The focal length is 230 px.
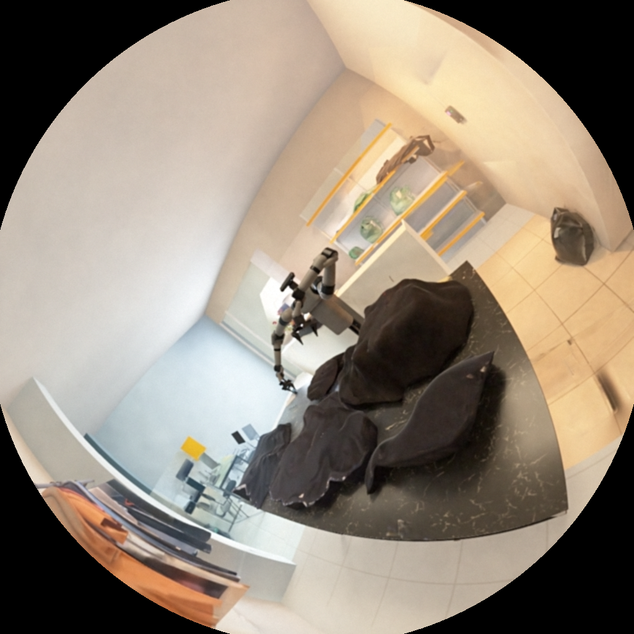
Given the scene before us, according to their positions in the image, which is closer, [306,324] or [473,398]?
[473,398]

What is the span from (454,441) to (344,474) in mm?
389

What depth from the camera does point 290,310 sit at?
159.3 cm

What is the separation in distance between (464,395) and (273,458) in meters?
1.047

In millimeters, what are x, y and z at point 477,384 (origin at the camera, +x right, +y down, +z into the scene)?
(332, 140, 375)

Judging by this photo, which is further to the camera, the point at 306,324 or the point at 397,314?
the point at 306,324

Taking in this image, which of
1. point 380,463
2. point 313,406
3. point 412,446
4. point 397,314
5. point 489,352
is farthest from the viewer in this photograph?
point 313,406

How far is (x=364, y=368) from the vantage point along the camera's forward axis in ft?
2.480

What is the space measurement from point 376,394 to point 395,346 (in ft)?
0.680

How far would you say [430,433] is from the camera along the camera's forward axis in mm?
366

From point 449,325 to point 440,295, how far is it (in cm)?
17.0

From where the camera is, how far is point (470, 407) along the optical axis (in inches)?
13.47

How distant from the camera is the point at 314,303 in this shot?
4.970ft

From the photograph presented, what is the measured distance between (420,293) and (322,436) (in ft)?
2.163

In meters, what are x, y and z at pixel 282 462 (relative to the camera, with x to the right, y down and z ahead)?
(-0.169, 0.702, 0.933)

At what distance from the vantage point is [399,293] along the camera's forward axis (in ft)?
2.640

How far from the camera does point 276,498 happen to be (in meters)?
0.725

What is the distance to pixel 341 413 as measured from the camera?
844 mm

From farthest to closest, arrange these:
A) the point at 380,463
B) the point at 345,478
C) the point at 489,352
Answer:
the point at 345,478 → the point at 380,463 → the point at 489,352

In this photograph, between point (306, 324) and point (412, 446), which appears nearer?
point (412, 446)

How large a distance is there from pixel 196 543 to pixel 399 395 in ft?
4.157

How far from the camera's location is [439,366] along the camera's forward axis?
61.5 centimetres

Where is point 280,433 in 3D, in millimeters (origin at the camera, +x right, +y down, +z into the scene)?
(-220, 708, 1239)
